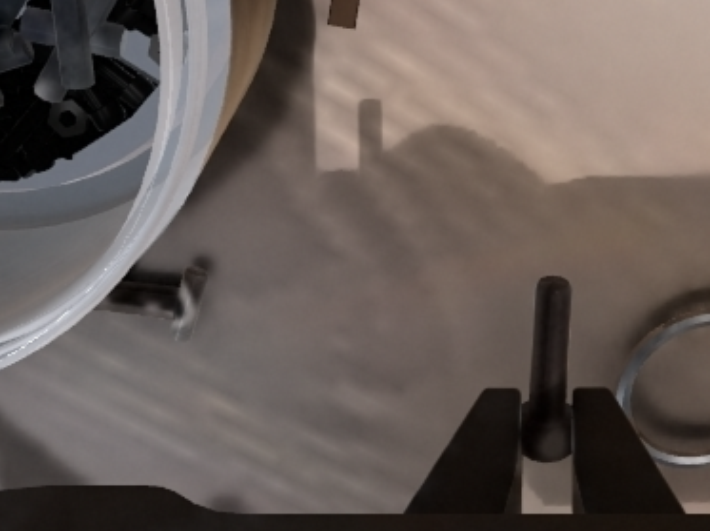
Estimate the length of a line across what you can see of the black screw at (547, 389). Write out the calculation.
Physical span ≈ 2.0 cm
Endpoints: (547, 275), (547, 462)
Apparent span = 462 - 275 = 187 px
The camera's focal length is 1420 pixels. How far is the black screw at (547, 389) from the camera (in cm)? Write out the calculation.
Distance = focal length · physical span / apparent span = 1420 · 2.0 / 187 = 15.2 cm
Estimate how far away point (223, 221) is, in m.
0.26
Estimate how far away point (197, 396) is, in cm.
26.9
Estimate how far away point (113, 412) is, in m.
0.27
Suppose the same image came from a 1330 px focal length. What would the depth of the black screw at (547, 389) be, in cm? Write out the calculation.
Distance = focal length · physical span / apparent span = 1330 · 2.0 / 187 = 14.2 cm
